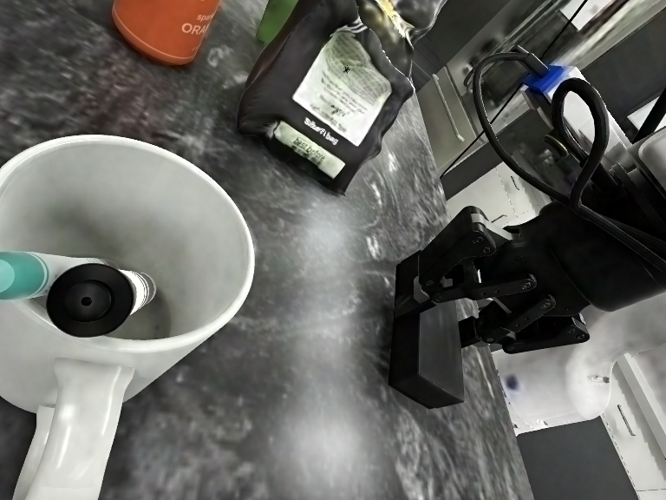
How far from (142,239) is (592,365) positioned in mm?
490

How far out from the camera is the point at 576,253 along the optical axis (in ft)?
0.66

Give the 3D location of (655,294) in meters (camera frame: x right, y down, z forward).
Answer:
(0.176, 0.024, 0.200)

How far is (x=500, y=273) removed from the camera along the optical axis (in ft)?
0.79

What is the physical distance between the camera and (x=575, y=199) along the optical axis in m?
0.18

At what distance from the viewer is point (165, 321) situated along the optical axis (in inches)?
7.76

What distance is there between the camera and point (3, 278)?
6.8 centimetres

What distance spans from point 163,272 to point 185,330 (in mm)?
38

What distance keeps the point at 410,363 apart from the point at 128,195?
0.20 m

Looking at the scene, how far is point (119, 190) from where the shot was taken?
0.502 ft

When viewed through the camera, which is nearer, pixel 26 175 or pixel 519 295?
pixel 26 175

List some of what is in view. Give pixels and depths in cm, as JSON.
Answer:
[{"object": "black rectangular block", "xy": [414, 366], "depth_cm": 25.2}, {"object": "black snack bag", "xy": [340, 75], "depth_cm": 32.7}]

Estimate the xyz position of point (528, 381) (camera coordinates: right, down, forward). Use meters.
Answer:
(0.246, 0.165, 0.459)

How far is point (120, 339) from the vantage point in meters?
0.10

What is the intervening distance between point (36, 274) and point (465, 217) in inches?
8.43

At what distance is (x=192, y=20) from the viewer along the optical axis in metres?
0.28

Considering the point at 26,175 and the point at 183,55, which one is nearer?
the point at 26,175

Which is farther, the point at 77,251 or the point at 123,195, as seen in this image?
the point at 77,251
